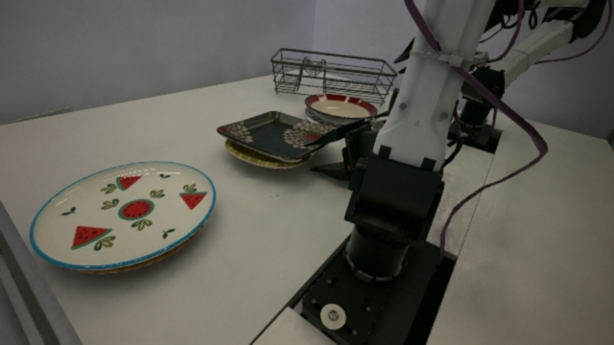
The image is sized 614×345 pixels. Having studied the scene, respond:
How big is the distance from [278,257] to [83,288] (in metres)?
0.21

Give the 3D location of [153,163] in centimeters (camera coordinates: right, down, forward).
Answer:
(-24.4, -1.5, 42.7)

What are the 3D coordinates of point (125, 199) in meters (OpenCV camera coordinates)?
(-0.250, 0.038, 0.368)

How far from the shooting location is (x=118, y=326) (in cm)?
26.2

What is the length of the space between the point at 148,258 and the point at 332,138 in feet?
1.04

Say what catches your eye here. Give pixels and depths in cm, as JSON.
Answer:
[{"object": "white plate", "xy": [85, 216], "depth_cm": 33.7}, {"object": "black square plate", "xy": [278, 140], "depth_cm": 54.7}, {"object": "cream plate", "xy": [324, 103], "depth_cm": 80.0}, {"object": "black wire dish rack", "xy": [389, 75], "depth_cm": 81.5}]

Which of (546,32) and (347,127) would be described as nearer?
(347,127)

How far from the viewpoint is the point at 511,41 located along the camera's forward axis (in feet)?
1.47

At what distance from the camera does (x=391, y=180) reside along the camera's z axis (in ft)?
0.83

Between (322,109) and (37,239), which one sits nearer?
(37,239)

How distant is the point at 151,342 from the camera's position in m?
0.25

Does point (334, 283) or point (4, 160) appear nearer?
point (334, 283)

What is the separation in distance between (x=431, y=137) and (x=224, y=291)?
269mm

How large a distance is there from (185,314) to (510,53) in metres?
0.87

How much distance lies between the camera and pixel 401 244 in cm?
27.5

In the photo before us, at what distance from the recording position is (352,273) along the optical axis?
309 millimetres

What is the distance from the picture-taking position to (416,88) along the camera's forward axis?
8.70 inches

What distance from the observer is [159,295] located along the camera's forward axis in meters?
0.29
